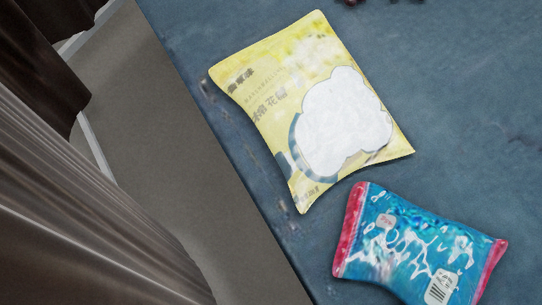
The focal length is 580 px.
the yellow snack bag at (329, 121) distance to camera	74.9 centimetres
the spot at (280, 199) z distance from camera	76.1 centimetres
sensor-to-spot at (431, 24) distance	83.1 centimetres
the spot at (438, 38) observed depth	82.2 centimetres
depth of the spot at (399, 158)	76.8 centimetres
